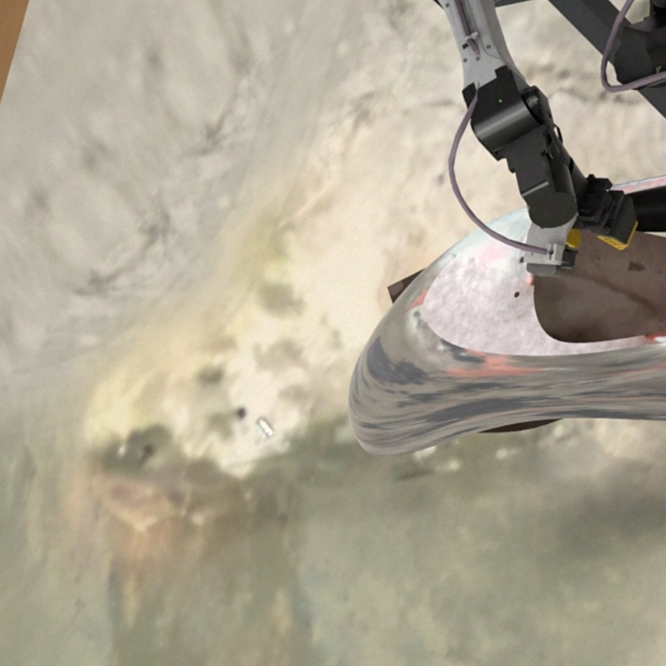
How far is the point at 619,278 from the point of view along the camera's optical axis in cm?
370.1

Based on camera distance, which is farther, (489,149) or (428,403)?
(428,403)

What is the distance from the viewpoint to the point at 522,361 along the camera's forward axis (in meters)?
3.539

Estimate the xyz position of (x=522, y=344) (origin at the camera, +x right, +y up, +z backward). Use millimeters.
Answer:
(237, -14, -3548)

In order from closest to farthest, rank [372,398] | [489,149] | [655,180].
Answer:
1. [489,149]
2. [655,180]
3. [372,398]

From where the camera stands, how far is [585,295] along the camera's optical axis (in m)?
3.700

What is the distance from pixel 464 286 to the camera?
11.976 feet

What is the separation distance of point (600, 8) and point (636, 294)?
433 mm

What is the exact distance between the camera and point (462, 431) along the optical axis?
3768mm

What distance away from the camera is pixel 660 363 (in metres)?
3.448

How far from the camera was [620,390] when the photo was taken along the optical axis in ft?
11.591

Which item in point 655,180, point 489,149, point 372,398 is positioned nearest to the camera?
point 489,149

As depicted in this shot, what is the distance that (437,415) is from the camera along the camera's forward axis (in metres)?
3.742

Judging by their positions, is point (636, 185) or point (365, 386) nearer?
point (636, 185)

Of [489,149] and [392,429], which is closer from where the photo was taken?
[489,149]

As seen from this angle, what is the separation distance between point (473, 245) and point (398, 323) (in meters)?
0.149

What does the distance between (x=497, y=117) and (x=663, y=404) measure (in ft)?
1.644

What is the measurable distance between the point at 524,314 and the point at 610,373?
5.74 inches

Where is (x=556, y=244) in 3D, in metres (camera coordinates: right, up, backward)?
(0.261, 0.103, -3.318)

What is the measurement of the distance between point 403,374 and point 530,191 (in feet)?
1.806

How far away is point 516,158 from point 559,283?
1.502ft

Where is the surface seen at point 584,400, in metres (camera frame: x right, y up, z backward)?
(0.316, -0.085, -3.575)

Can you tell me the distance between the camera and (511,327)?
3.571 meters
